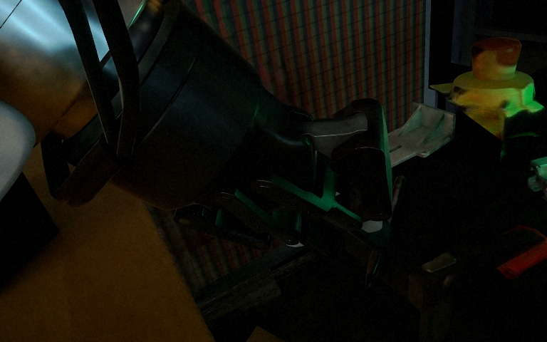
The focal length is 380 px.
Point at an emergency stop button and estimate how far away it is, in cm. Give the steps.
Pixel: (496, 83)
Edges: (471, 59), (540, 136)
Apparent size = √((540 - 471)² + (136 - 59)²) = 103 px
True size ≈ 8.9 cm
Depth = focal length · true size / apparent size = 380 · 8.9 / 103 = 32.8 cm
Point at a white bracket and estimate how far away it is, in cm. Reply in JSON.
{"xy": [429, 120], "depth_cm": 41.7}
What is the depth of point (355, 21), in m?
1.07
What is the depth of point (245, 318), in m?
1.25
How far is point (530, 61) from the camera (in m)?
1.57
